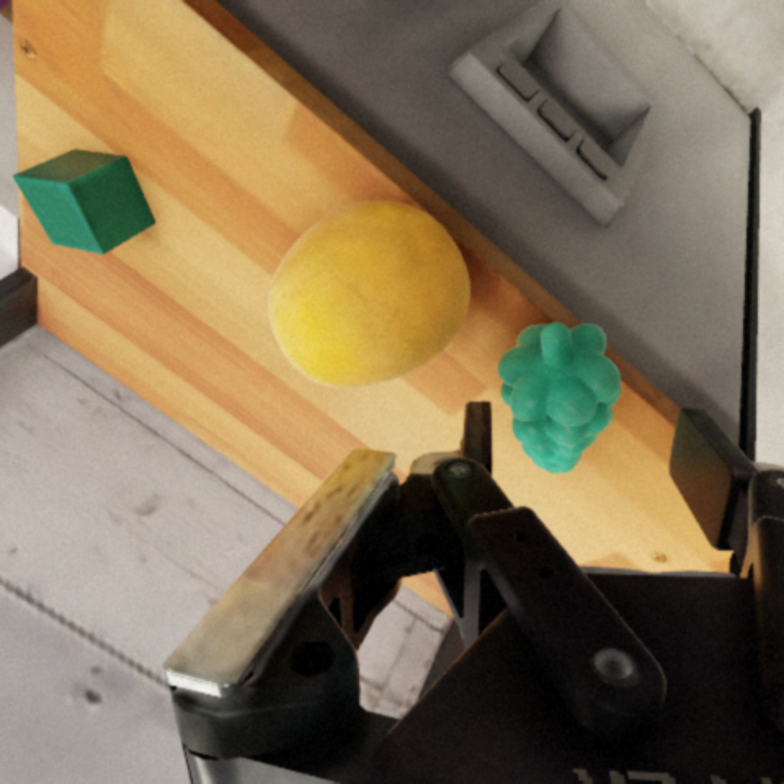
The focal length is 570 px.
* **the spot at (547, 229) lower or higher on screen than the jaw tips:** higher
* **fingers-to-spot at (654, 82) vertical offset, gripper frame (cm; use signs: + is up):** 12.6
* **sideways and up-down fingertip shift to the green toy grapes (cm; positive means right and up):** (-0.8, 0.5)
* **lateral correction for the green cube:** left
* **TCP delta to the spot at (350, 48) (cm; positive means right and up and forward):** (-8.5, 11.4, 11.7)
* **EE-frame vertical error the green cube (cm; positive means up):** 6.2
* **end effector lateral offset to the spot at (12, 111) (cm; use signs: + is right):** -28.9
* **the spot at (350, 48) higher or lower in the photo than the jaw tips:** higher
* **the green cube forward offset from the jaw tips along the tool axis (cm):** 6.9
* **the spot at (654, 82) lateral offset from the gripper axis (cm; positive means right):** 10.9
